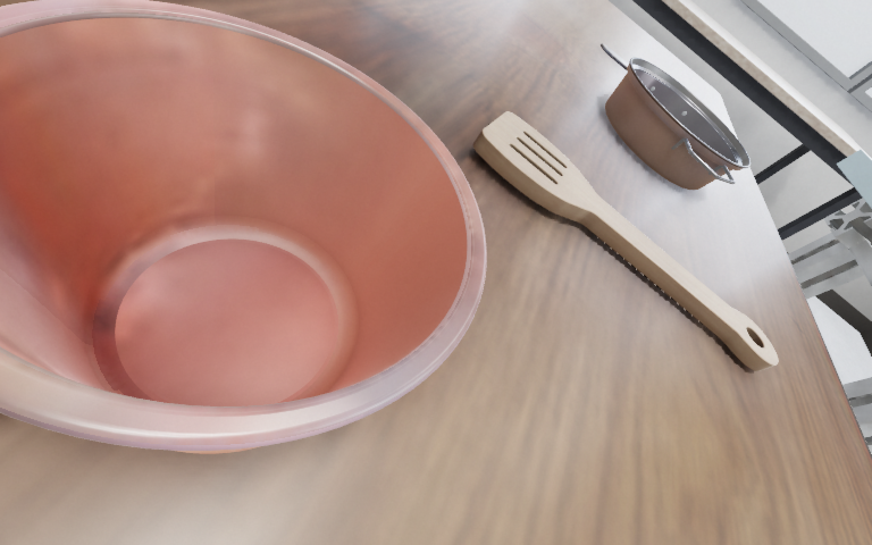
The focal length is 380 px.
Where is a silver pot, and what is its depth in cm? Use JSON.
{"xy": [652, 127], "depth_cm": 21.9}
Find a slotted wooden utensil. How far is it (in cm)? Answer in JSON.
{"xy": [533, 173], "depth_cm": 14.1}
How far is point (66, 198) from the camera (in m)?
0.05
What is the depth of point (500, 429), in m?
0.09
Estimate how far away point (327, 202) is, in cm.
7.7
